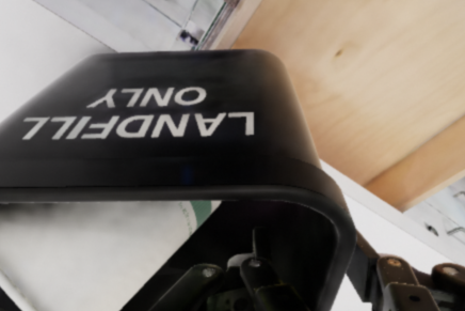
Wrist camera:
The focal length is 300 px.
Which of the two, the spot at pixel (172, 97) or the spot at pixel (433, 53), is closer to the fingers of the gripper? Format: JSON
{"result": "spot at pixel (172, 97)"}
